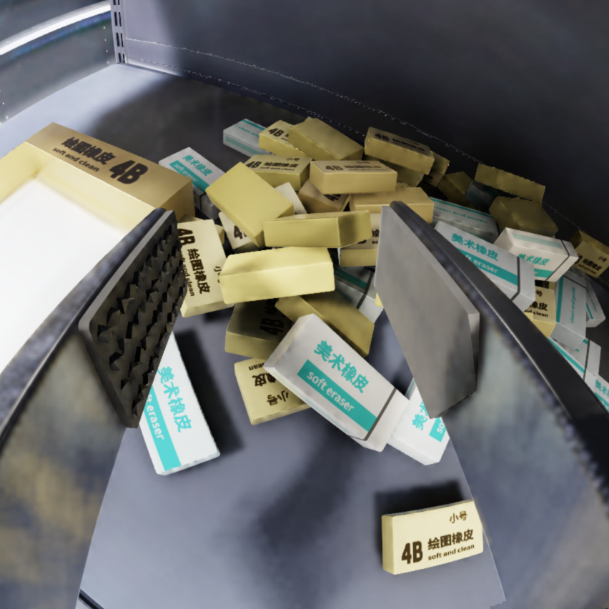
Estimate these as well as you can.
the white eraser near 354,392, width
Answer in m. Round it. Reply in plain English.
A gripper closing on the white eraser near 354,392 needs an opening of about 0.02 metres.
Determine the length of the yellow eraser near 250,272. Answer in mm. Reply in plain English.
The span of the yellow eraser near 250,272 along its longest direction is 37 millimetres.
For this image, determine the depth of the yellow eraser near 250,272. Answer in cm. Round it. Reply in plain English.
In this image, the depth of the yellow eraser near 250,272 is roughly 11 centimetres.
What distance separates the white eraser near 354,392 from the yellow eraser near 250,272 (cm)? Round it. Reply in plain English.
In the real scene, the white eraser near 354,392 and the yellow eraser near 250,272 are separated by 5 centimetres, point to point.
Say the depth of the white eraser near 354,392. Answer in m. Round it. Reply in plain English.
Measured from the camera, the white eraser near 354,392 is 0.11 metres away.
